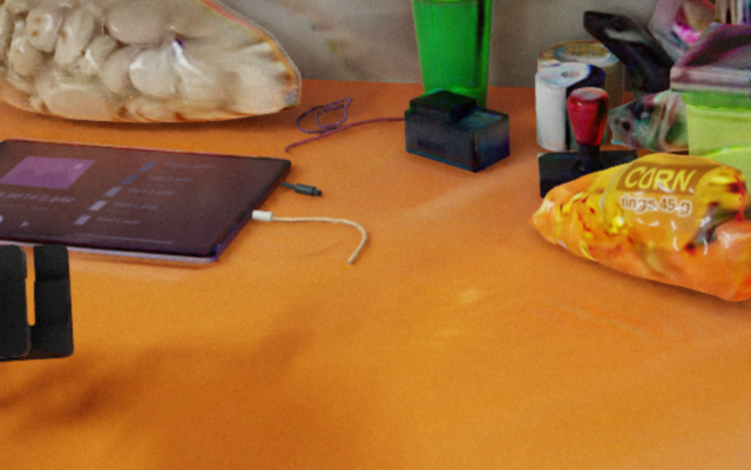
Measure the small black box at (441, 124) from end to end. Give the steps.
Physical size: about 8.8 cm
Edges: (403, 113), (510, 146)
Size in pixels = sqrt((510 - 403)^2 + (146 - 113)^2) = 112 px
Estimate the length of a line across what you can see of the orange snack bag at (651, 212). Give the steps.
Physical size: about 8.5 cm
Edges: (635, 276), (667, 153)
Size in pixels = sqrt((667 - 635)^2 + (276 - 153)^2) = 127 px
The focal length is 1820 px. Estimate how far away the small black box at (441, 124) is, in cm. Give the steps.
Distance from the camera = focal length * physical size / size in pixels = 1820 * 8.8 / 112 = 143.0 cm
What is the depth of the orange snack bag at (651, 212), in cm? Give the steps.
Distance from the camera = focal length * physical size / size in pixels = 1820 * 8.5 / 127 = 121.8 cm
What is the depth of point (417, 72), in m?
1.594
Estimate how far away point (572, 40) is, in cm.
154.0
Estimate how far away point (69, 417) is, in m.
1.120
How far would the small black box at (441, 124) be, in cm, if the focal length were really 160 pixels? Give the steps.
Distance from the camera = focal length * physical size / size in pixels = 160 * 8.8 / 112 = 12.6 cm
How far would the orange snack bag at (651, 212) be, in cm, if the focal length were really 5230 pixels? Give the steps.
Distance from the camera = focal length * physical size / size in pixels = 5230 * 8.5 / 127 = 350.0 cm
